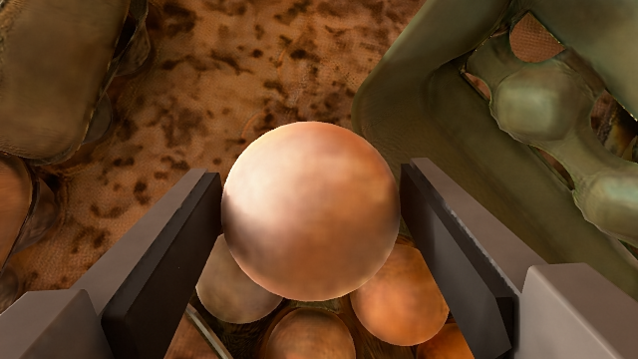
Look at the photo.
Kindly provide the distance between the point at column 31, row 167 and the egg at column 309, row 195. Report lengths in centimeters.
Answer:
17.4 centimetres
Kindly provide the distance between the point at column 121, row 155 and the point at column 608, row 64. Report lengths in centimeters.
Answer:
23.4 centimetres
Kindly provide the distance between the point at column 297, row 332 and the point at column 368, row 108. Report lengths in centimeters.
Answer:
10.2 centimetres
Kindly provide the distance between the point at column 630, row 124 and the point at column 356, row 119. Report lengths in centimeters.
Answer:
16.5 centimetres
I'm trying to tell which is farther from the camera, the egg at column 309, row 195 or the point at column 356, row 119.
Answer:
The point at column 356, row 119
